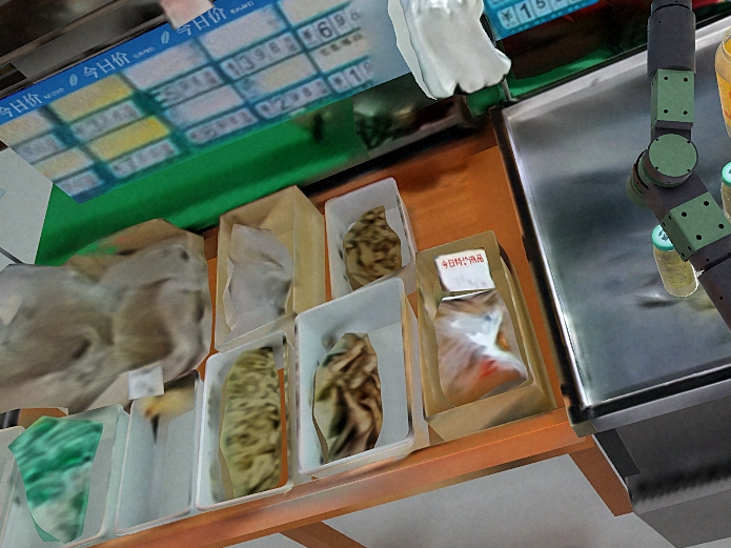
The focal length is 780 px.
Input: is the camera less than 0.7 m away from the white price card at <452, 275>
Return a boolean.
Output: False
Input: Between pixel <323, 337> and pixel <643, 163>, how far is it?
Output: Straight line: 0.97 m.
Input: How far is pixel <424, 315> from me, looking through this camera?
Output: It's about 1.61 m away.
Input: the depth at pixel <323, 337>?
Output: 1.80 m from the camera.
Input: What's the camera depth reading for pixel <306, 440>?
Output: I'd estimate 1.58 m.
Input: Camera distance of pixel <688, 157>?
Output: Estimated at 0.95 m.
